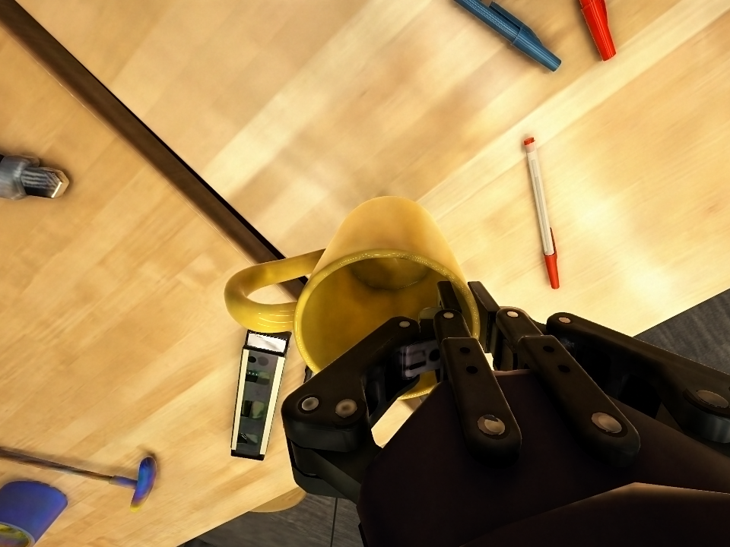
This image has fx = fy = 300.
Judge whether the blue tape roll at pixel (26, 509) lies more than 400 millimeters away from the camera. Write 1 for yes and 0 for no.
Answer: 1
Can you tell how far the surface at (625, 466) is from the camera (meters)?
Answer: That's 0.055 meters.
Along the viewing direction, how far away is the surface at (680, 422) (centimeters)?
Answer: The surface at (680, 422) sits about 6.8 centimeters away.
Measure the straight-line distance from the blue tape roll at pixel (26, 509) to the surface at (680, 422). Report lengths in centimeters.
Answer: 74.3 centimeters
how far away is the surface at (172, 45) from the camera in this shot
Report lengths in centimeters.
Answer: Close to 23.1 centimeters.
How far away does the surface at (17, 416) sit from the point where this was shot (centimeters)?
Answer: 43.7 centimeters.
